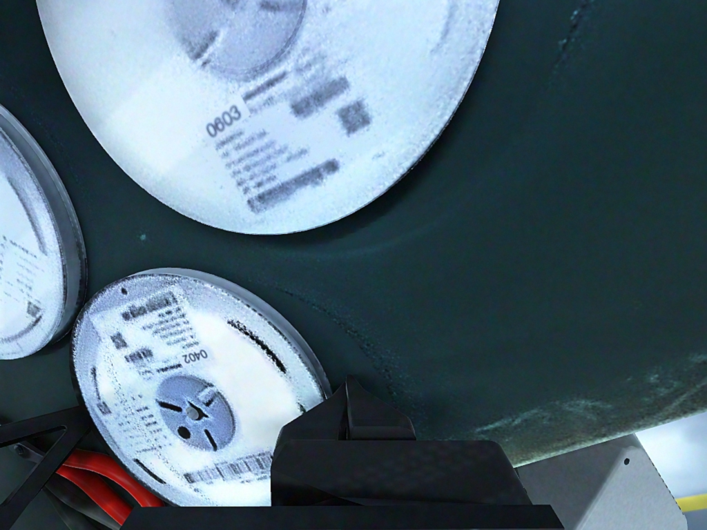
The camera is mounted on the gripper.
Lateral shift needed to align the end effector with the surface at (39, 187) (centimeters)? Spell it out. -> left by sixteen centimetres
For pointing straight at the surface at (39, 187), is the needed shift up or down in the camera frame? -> up
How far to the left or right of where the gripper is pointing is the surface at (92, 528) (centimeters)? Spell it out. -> left by twenty-two centimetres
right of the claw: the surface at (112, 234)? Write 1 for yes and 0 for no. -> 0
